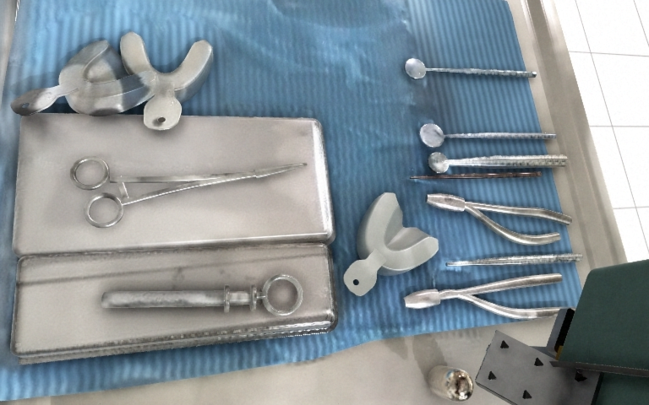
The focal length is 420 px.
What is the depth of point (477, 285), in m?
0.358
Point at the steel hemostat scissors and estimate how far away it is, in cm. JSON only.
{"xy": [206, 179], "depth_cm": 30.8}
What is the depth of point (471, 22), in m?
0.437
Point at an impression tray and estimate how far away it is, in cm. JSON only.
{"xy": [99, 81], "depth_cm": 31.2}
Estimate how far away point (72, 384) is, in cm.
27.1
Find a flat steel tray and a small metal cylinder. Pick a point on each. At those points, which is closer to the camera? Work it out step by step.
Flat steel tray: at (280, 143), depth ≈ 33.4 cm
Small metal cylinder: at (460, 390), depth ≈ 29.8 cm
Comparison: 29.8 < 33.4
Answer: small metal cylinder
